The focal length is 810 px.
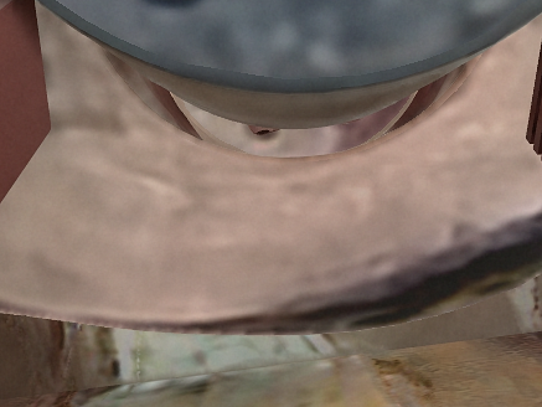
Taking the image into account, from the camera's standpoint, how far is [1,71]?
0.330 ft

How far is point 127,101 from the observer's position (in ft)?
0.677

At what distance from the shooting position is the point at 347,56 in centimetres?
9.7

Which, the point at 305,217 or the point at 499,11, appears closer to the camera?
the point at 499,11

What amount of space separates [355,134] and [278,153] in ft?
0.091

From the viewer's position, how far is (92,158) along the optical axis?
19.9 cm

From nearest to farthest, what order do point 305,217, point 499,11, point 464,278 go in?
point 499,11
point 464,278
point 305,217

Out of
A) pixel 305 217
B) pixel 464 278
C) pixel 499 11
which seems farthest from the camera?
pixel 305 217

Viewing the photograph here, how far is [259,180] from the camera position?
0.203m

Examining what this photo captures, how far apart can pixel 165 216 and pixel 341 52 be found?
0.106 meters

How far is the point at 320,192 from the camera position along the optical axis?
0.200 meters

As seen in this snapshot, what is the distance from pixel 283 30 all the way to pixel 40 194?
0.109m

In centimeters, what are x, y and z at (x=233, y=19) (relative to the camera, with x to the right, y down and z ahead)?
(-0.4, -2.2, 9.7)

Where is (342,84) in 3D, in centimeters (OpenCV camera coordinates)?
(0.9, -1.4, 9.7)

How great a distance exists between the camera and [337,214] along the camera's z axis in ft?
0.635

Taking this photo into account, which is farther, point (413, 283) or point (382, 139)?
point (382, 139)

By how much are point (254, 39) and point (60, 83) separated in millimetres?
119

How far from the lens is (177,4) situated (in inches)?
3.81

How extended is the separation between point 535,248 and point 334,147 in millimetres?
119

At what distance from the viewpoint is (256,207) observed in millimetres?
199

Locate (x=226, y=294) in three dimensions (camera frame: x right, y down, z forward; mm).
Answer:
(-10, 21, 181)

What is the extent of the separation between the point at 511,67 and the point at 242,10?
0.123 metres

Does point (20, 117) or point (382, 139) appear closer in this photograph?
point (20, 117)
